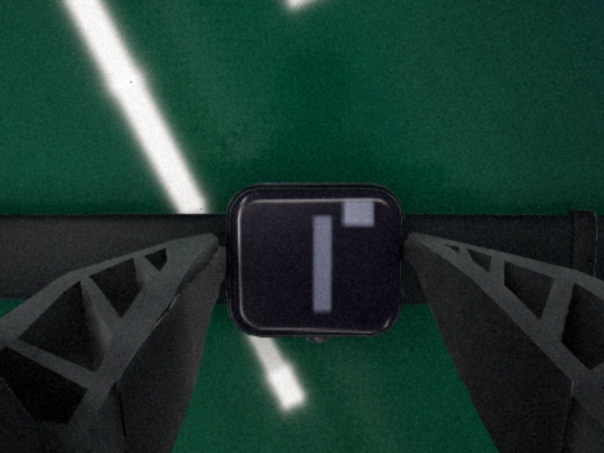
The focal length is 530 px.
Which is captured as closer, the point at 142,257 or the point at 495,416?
the point at 495,416

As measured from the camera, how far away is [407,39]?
12.4 centimetres

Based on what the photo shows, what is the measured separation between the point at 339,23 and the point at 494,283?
71 mm

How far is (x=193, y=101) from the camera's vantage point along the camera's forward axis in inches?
5.03

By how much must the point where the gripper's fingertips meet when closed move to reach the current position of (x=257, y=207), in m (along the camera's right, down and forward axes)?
(-0.013, -0.010, -0.006)

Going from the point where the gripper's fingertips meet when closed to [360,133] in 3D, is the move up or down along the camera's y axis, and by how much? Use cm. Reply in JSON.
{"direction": "up", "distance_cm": 2.9}

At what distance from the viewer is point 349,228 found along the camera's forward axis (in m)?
0.121

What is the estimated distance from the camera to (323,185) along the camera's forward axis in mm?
122

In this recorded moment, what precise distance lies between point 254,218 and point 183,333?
0.042 meters

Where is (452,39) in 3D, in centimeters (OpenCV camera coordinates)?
(3.5, -4.4, 12.4)

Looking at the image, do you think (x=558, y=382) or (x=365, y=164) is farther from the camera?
(x=365, y=164)

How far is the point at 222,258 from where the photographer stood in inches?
4.75

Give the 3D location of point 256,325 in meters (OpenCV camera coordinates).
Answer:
(-0.011, 0.023, 0.123)

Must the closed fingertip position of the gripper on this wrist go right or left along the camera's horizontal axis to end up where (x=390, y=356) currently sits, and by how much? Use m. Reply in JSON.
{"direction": "right", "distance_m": 0.021}

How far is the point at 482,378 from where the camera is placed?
0.082 metres

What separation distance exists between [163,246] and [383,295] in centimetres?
5.0

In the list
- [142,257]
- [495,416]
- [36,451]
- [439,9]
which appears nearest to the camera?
[36,451]

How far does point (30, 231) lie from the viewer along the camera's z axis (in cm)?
12.7

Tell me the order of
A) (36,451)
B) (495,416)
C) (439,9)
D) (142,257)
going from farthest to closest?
(439,9) → (142,257) → (495,416) → (36,451)

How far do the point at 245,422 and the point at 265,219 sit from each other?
0.064 metres

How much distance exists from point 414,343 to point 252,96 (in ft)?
0.252

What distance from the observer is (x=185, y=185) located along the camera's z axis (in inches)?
5.22

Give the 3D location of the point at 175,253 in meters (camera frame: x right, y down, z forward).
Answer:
(-0.025, 0.005, 0.105)

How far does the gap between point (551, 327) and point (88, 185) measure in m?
0.108

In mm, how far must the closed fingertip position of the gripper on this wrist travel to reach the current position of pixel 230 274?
20

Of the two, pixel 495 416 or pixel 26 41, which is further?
pixel 26 41

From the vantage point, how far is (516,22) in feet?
0.405
